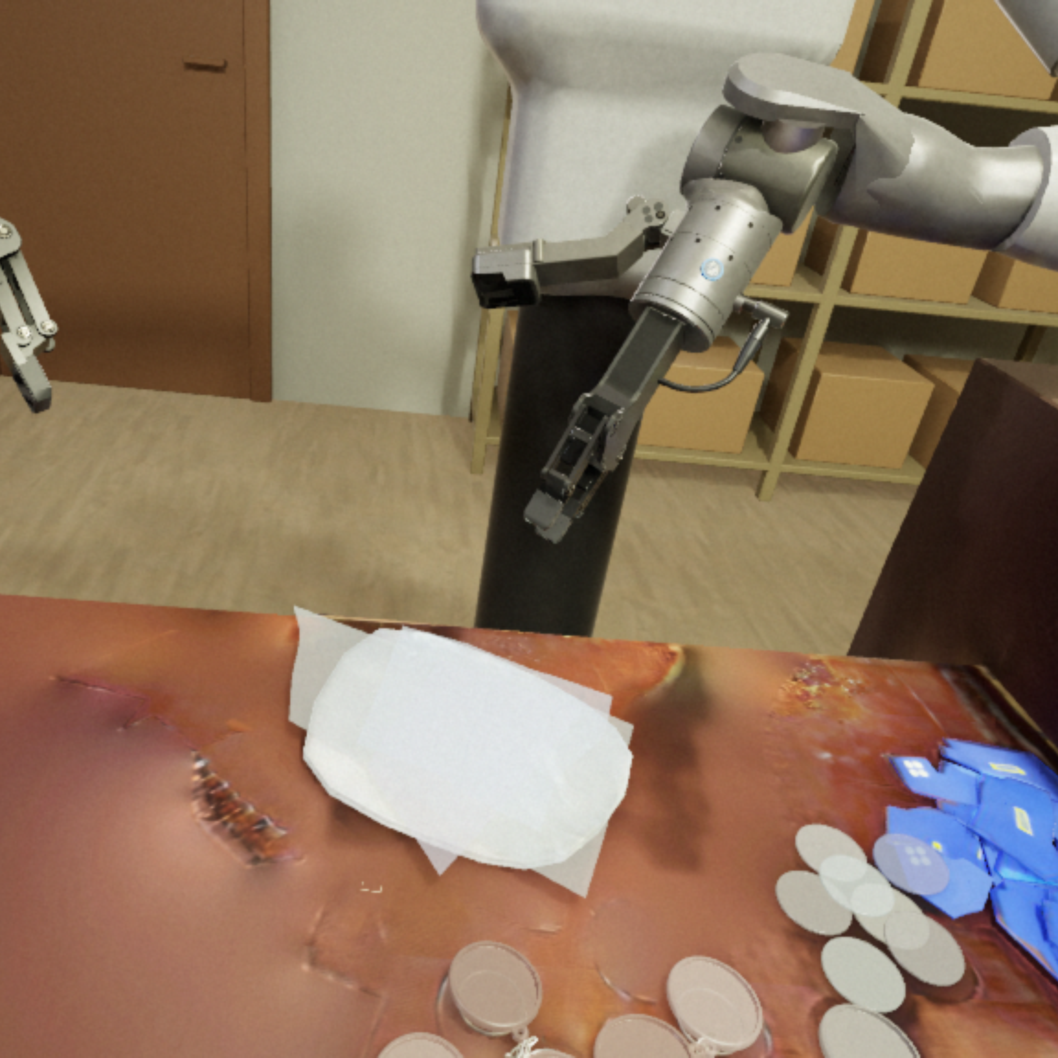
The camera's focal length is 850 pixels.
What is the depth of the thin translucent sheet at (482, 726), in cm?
51.6
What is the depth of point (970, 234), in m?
0.533
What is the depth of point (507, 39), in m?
0.581
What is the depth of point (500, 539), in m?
0.835
